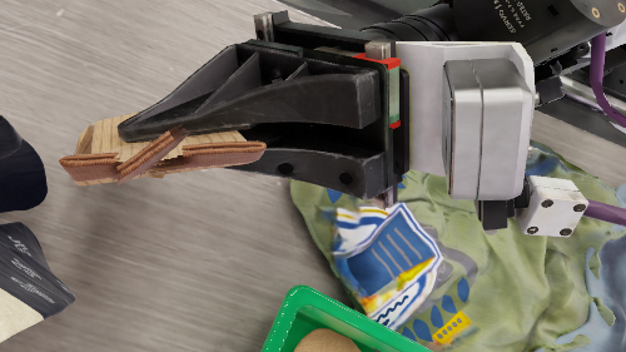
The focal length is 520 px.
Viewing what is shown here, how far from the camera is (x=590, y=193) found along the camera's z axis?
0.527 metres

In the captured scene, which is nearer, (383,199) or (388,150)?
(388,150)

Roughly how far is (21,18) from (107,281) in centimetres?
24.6

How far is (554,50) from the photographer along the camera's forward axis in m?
0.250

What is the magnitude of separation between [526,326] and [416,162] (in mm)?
315

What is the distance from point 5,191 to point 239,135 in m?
0.237

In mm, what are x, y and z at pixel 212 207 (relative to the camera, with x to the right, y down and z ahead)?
(-91, 28, 464)

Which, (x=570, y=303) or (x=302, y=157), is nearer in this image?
(x=302, y=157)

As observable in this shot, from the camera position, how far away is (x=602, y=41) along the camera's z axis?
0.960ft

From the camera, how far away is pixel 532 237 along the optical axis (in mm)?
493

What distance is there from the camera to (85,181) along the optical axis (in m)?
0.179

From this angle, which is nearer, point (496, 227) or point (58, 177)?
point (496, 227)

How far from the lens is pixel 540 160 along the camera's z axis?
1.821 feet

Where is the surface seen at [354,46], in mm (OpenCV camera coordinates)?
(19, -60, 248)

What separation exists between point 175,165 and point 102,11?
34.5cm

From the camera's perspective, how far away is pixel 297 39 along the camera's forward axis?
0.276 m

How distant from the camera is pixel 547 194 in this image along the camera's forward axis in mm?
205

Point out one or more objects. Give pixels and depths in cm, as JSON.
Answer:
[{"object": "brown sock", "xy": [178, 150], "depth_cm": 22.0}]
